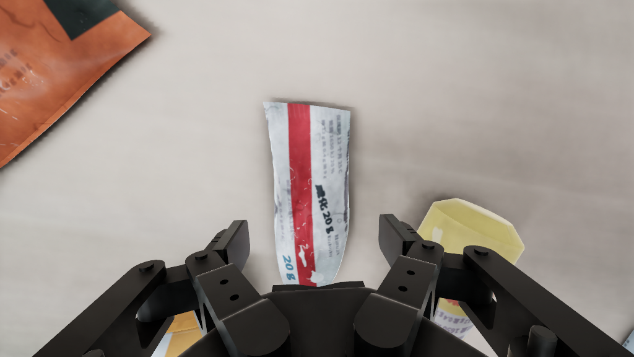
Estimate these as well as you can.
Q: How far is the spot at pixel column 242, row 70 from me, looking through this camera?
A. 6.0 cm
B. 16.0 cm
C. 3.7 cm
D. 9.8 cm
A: B. 16.0 cm
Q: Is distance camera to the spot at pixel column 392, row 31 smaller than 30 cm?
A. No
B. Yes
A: B. Yes
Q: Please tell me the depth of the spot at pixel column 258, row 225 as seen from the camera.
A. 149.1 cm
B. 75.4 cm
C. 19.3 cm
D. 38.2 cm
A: C. 19.3 cm
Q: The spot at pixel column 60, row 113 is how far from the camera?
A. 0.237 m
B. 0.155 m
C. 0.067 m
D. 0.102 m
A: B. 0.155 m
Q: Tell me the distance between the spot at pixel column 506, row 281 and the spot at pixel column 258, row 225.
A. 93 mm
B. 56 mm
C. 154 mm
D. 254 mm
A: C. 154 mm
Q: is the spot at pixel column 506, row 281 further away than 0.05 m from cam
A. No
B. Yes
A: B. Yes
